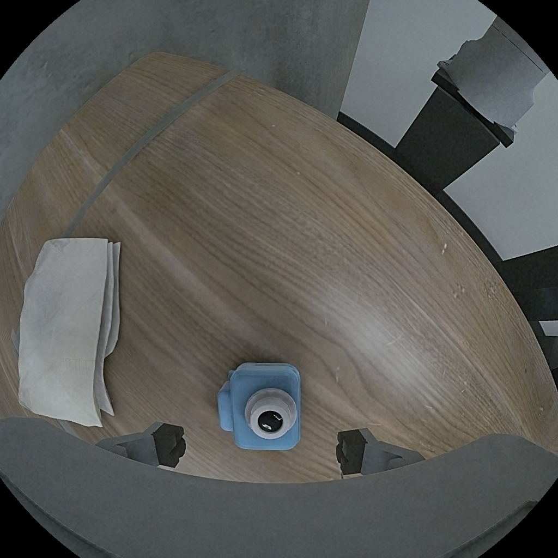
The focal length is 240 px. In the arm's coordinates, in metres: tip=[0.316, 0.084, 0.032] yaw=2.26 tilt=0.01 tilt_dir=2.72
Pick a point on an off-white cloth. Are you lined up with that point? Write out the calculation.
Off-white cloth: at (73, 334)
Where the gripper would land: (261, 423)
Error right in the image ≈ -0.177 m
Error up in the image ≈ 0.038 m
Image right, in the arm's axes = (cos(yaw), sin(yaw)) = (cos(2.26), sin(2.26)) = (-0.636, 0.772)
Image up, in the arm's axes = (-sin(yaw), cos(yaw)) = (-0.772, -0.636)
Move = error right × image right + error up × image up = -0.177 × (-0.636, 0.772) + 0.038 × (-0.772, -0.636) = (0.083, -0.161) m
Goal = tip + move = (0.316, 0.084) + (0.083, -0.161) = (0.399, -0.077) m
Distance to move = √(0.083² + (-0.161)²) = 0.181 m
Lined up (within 0.02 m)? 0.181 ≥ 0.02, so no
